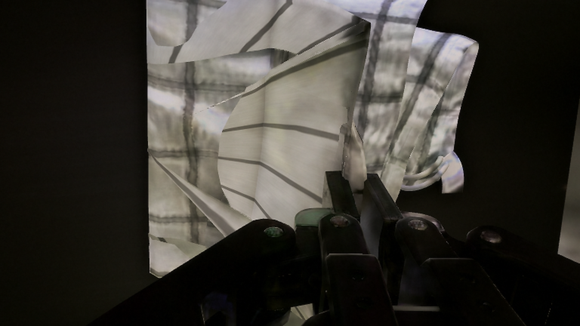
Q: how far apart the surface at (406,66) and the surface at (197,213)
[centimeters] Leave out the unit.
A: 11.9
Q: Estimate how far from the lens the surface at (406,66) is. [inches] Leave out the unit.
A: 7.6
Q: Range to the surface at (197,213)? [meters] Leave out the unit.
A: 0.223
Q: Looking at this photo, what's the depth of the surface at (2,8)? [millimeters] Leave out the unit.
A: 184
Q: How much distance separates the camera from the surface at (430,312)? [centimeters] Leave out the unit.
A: 9.6
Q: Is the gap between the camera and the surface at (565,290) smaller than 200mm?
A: Yep.
